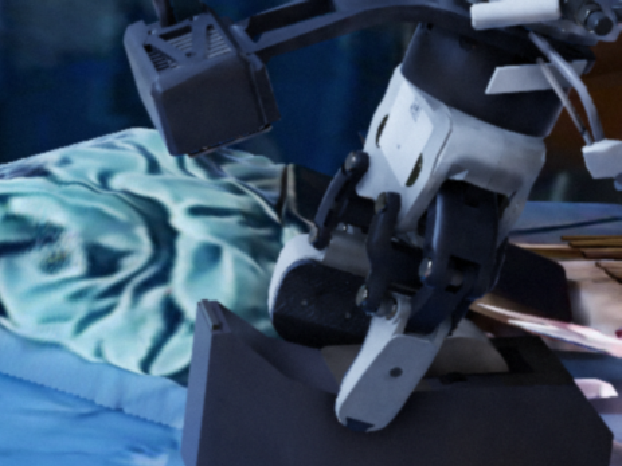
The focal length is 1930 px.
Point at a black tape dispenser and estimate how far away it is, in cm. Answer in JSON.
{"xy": [528, 402], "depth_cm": 70.5}
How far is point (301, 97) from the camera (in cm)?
149.1
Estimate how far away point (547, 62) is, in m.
0.642
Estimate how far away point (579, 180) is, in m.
1.508
